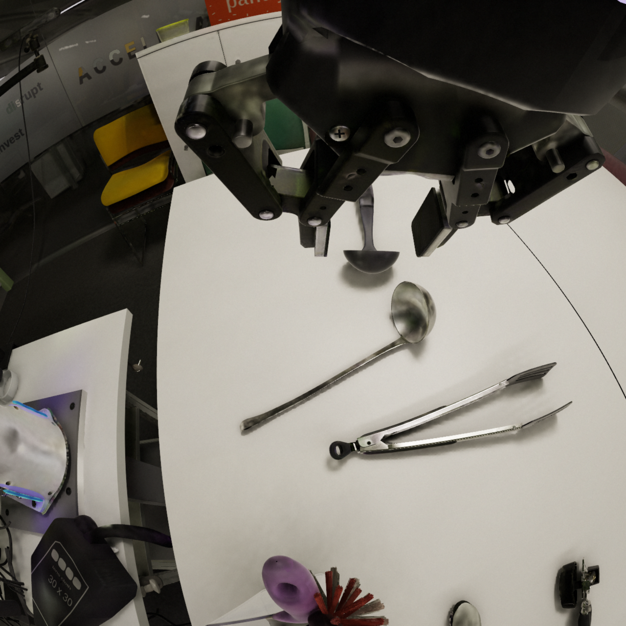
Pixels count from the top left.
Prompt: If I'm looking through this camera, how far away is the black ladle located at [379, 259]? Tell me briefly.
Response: The black ladle located at [379, 259] appears at a camera distance of 48.2 cm.

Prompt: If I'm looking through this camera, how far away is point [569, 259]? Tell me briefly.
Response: Point [569, 259] appears at a camera distance of 50.9 cm.

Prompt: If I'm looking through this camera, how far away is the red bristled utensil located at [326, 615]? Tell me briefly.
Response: The red bristled utensil located at [326, 615] appears at a camera distance of 12.0 cm.

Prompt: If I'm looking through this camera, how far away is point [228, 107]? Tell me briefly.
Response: Point [228, 107] appears at a camera distance of 6.8 cm.

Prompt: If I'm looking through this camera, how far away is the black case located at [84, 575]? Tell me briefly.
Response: The black case located at [84, 575] appears at a camera distance of 21.4 cm.

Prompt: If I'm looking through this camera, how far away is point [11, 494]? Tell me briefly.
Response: Point [11, 494] appears at a camera distance of 24.8 cm.

